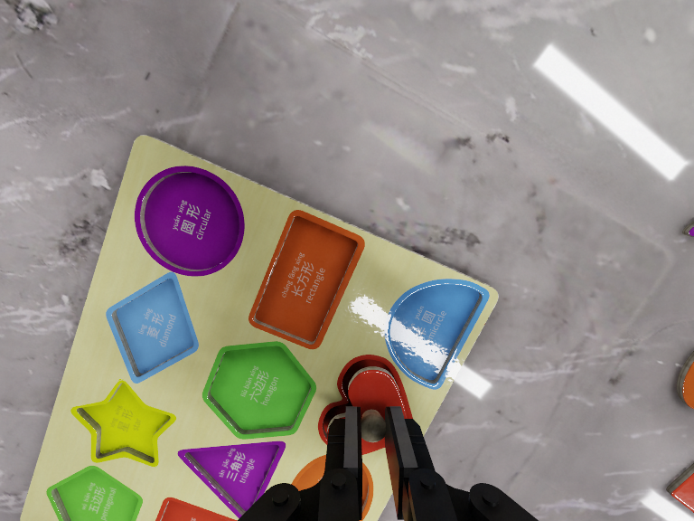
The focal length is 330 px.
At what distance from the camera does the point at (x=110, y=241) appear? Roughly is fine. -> 15 cm
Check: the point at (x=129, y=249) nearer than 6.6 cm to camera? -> no
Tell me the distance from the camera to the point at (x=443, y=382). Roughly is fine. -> 16 cm
